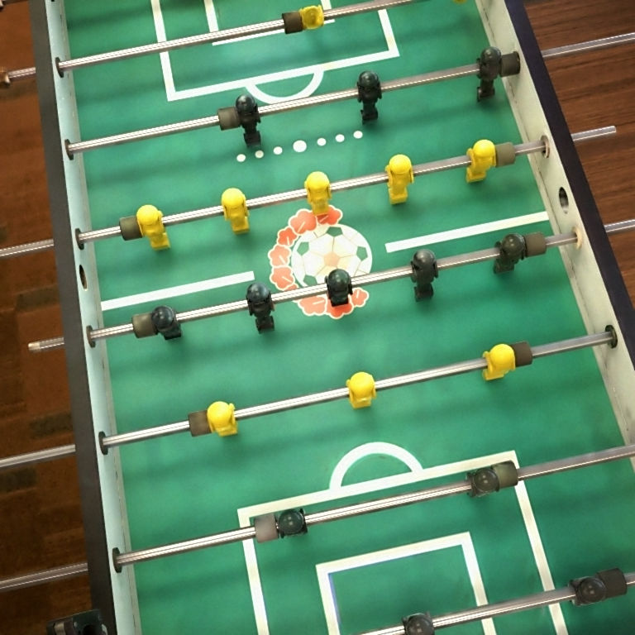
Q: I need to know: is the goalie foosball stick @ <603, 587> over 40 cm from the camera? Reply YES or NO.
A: YES
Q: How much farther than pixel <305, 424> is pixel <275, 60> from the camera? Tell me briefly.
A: Depth difference is 22 cm.
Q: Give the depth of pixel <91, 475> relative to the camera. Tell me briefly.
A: About 107 cm.
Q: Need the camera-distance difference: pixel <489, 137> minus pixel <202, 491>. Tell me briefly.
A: 18 cm, approximately.
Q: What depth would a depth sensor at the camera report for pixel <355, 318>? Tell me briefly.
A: I'd estimate 125 cm.
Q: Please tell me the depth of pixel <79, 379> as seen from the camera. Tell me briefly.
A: About 112 cm.
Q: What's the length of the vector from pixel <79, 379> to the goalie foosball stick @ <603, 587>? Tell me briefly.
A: My estimate is 69 cm.
